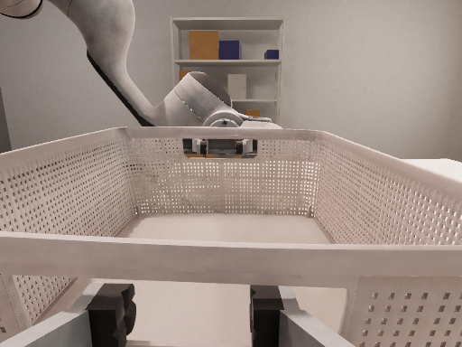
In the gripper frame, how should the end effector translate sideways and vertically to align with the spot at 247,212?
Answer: right: 0.039 m; down: 0.079 m
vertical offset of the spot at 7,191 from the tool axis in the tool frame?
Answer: up: 0.012 m
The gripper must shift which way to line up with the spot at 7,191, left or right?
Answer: left
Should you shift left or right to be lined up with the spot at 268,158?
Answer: right
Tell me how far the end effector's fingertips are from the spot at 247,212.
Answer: 0.324 m
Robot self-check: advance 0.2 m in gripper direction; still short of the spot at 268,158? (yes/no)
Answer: yes
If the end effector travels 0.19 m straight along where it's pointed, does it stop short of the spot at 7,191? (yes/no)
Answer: no
